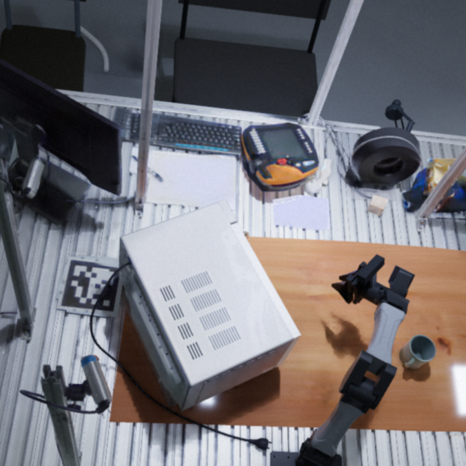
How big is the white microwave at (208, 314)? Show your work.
True size: about 48.3 cm
Edges: (165, 220), (241, 383)
Size in the image = sqrt((241 - 165)^2 + (383 - 220)^2) = 180 px
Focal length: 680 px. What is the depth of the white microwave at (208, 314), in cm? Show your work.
Distance = focal length * true size / size in the image = 680 * 48.3 / 180 = 182.5 cm
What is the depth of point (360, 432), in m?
1.921
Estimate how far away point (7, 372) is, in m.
1.853
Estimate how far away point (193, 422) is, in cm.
185.3
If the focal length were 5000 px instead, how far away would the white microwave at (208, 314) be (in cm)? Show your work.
Distance = focal length * true size / size in the image = 5000 * 48.3 / 180 = 1341.7 cm
